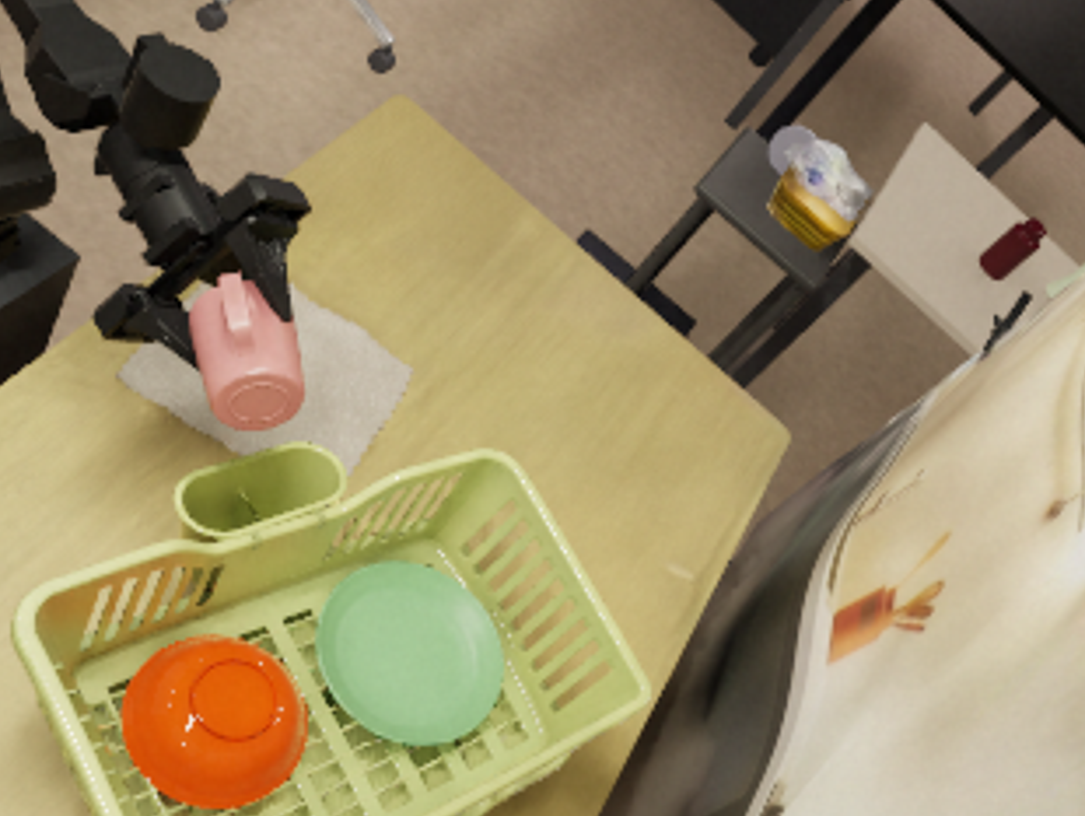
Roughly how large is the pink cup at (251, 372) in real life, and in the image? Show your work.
Actual size ≈ 11.9 cm
Edges: (232, 273), (263, 430)
Apparent size = √((263 − 232)² + (430 − 273)²) = 160 px
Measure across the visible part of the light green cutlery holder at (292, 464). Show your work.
Actual size ≈ 14.6 cm
Edges: (182, 522), (346, 473)
Apparent size = √((346 − 182)² + (522 − 473)²) = 171 px
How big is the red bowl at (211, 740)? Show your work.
Actual size ≈ 13.8 cm
Edges: (215, 633), (215, 808)
Apparent size = 808 − 633 = 175 px
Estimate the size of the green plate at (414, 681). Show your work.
Actual size ≈ 17.8 cm
Edges: (339, 583), (478, 722)
Apparent size = √((478 − 339)² + (722 − 583)²) = 197 px
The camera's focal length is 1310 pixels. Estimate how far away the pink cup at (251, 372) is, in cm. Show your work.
Distance = focal length × actual size ÷ apparent size = 1310 × 11.9 ÷ 160 = 97.4 cm
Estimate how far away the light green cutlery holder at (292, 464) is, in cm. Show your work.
Distance = focal length × actual size ÷ apparent size = 1310 × 14.6 ÷ 171 = 111.8 cm
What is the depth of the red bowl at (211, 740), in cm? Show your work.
Distance = focal length × actual size ÷ apparent size = 1310 × 13.8 ÷ 175 = 103.3 cm
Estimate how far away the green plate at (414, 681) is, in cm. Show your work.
Distance = focal length × actual size ÷ apparent size = 1310 × 17.8 ÷ 197 = 118.4 cm
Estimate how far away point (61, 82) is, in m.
0.992
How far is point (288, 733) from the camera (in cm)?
106.8
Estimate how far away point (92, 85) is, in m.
1.008
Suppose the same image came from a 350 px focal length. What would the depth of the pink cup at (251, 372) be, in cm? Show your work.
Distance = focal length × actual size ÷ apparent size = 350 × 11.9 ÷ 160 = 26.0 cm
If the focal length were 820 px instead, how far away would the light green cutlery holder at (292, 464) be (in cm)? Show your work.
Distance = focal length × actual size ÷ apparent size = 820 × 14.6 ÷ 171 = 70.0 cm
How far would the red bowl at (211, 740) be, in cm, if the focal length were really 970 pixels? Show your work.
Distance = focal length × actual size ÷ apparent size = 970 × 13.8 ÷ 175 = 76.5 cm
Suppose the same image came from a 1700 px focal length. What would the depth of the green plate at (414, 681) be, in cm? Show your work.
Distance = focal length × actual size ÷ apparent size = 1700 × 17.8 ÷ 197 = 153.6 cm
